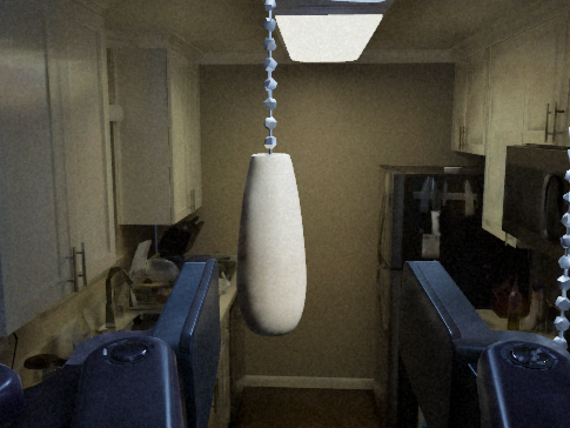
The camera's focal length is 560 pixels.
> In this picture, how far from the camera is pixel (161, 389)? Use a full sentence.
The range from the camera to pixel (161, 389) is 66 millimeters.
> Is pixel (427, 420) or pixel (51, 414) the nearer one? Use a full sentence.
Looking at pixel (427, 420) and pixel (51, 414), what sits nearer the lens is pixel (51, 414).
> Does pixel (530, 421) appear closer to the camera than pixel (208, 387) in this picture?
yes
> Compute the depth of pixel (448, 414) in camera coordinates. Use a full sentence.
The camera is separated from pixel (448, 414) by 85 millimeters.
